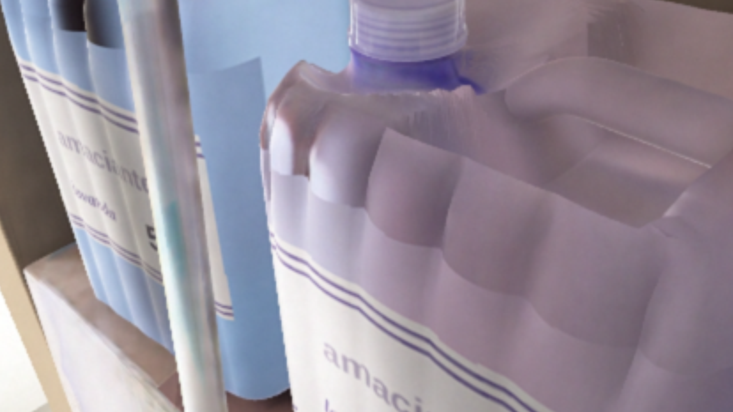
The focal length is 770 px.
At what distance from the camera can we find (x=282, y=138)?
0.262 meters

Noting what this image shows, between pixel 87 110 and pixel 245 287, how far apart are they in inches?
4.80

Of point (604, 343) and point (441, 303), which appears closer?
point (604, 343)

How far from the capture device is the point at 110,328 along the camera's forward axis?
0.522m

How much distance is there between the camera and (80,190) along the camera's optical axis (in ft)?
1.500

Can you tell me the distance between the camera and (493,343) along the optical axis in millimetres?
222

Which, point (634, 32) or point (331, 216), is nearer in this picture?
point (331, 216)

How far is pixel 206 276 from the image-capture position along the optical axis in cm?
34.1

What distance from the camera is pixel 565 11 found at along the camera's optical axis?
1.045 feet

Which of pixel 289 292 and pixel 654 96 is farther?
pixel 289 292

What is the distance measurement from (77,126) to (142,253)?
7.9cm

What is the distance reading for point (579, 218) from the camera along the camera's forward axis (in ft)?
0.638

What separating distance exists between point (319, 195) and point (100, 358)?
0.336 metres

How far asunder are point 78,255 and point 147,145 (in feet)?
1.044

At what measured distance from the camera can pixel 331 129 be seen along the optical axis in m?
0.248

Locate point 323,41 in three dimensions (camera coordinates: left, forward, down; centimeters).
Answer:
(2.1, 37.3, -7.9)

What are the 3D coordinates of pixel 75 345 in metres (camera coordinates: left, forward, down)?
(0.213, 0.561, 0.102)

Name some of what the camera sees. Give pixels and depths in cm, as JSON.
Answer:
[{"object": "broom handle", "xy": [163, 105], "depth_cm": 29.4}, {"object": "bottle cap", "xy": [438, 30], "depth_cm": 29.6}]
